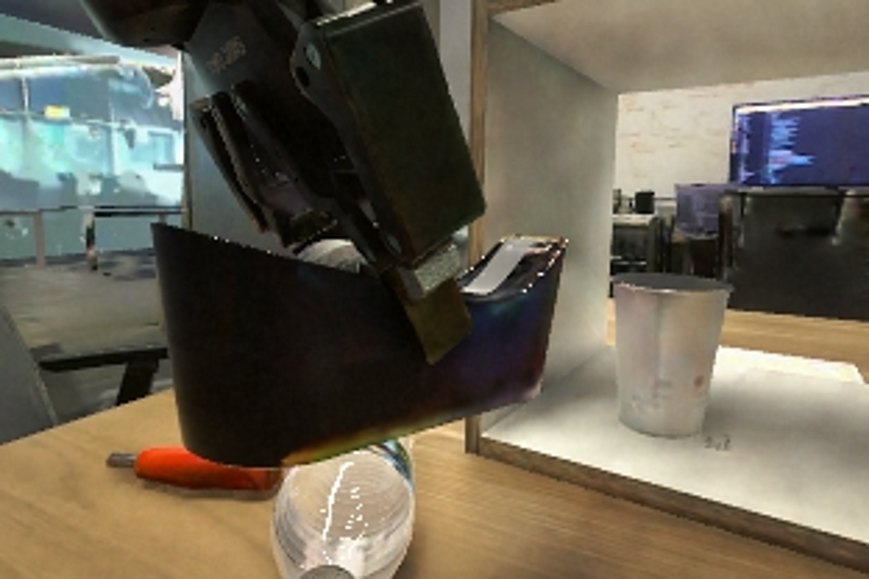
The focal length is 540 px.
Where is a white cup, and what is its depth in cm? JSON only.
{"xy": [686, 313], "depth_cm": 35.8}
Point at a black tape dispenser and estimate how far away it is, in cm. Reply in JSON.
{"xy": [243, 385], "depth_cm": 15.1}
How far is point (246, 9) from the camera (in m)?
0.135
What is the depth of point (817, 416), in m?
0.423
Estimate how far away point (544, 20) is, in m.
0.356
